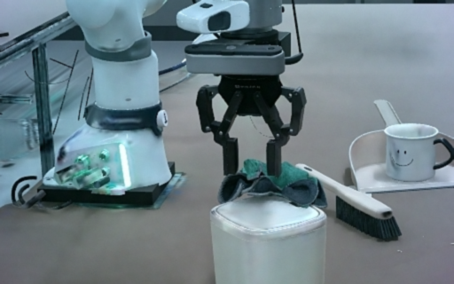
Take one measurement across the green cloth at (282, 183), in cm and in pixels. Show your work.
True span ≈ 14.1 cm
Edge pixels: (222, 180), (322, 185)
Span in the image = √((322 − 222)² + (185 − 180)²) = 100 px
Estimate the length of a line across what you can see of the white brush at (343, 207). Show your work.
True span ≈ 5.2 cm
Edge pixels: (338, 218), (354, 189)
Span in the image = √((354 − 338)² + (218 − 189)²) = 33 px
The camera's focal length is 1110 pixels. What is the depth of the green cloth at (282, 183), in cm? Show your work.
Depth = focal length × true span / span in the image = 1110 × 14.1 / 100 = 156.5 cm
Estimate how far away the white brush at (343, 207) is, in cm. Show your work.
Depth = focal length × true span / span in the image = 1110 × 5.2 / 33 = 174.9 cm
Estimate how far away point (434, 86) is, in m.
2.646
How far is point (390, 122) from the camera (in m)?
2.080
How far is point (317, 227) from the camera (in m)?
1.419
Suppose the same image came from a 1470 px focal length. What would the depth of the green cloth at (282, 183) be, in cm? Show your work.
Depth = focal length × true span / span in the image = 1470 × 14.1 / 100 = 207.3 cm
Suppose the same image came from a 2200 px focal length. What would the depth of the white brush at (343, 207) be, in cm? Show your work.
Depth = focal length × true span / span in the image = 2200 × 5.2 / 33 = 346.7 cm
